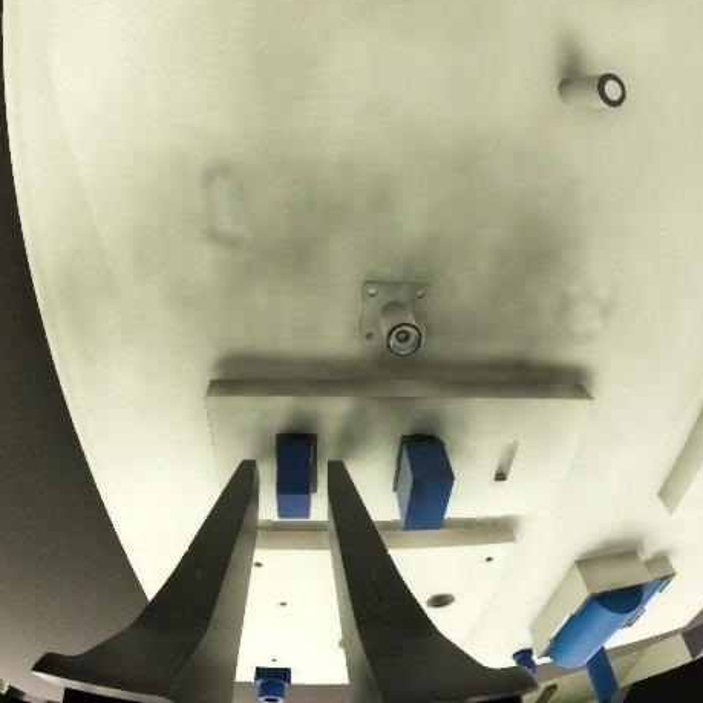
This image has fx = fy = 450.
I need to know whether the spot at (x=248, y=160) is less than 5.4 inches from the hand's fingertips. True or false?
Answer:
True.
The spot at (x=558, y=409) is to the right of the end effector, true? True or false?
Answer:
True.
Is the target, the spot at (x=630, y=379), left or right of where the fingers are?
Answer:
Right.
